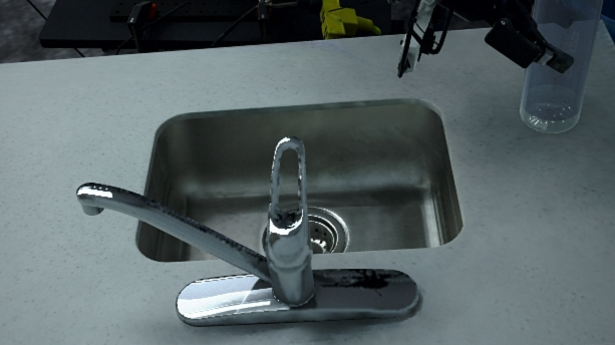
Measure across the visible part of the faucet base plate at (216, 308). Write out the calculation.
True size: about 25.5 cm
Opposite edges: (175, 302), (418, 290)
Size in the image = sqrt((418 - 175)^2 + (302 - 290)^2) = 243 px
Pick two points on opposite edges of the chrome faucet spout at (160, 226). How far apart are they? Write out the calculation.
True size: about 25.3 cm
Opposite edges: (76, 191), (312, 291)
Size in the image = sqrt((312 - 76)^2 + (291 - 191)^2) = 256 px
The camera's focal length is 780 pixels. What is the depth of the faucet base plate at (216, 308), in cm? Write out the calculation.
Depth = focal length * true size / size in the image = 780 * 25.5 / 243 = 81.9 cm
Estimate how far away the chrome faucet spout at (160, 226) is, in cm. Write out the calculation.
Depth = focal length * true size / size in the image = 780 * 25.3 / 256 = 77.1 cm
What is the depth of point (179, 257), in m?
1.076
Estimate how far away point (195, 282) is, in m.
0.842
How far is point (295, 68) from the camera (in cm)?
111.2
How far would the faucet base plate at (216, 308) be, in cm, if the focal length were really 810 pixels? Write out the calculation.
Depth = focal length * true size / size in the image = 810 * 25.5 / 243 = 85.0 cm
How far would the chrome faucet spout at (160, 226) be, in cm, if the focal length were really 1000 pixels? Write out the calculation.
Depth = focal length * true size / size in the image = 1000 * 25.3 / 256 = 98.8 cm
